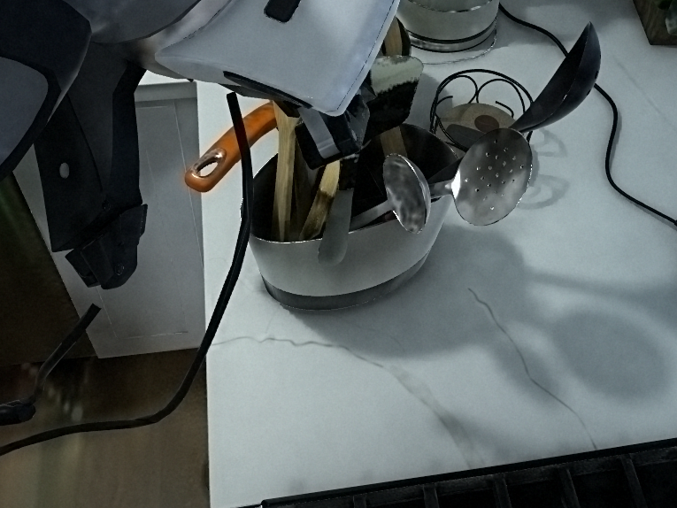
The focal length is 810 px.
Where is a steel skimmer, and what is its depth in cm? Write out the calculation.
Position in the image: (472, 160)
Endpoints: (456, 210), (529, 143)
Apparent span = √((529 - 456)² + (210 - 143)²) = 99 px
True span ≈ 8.5 cm
Distance = focal length · true span / apparent span = 810 · 8.5 / 99 = 69.5 cm
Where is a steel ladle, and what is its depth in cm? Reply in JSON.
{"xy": [398, 187], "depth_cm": 67.8}
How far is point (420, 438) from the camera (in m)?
0.73
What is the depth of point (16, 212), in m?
1.19
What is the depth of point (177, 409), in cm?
165.2
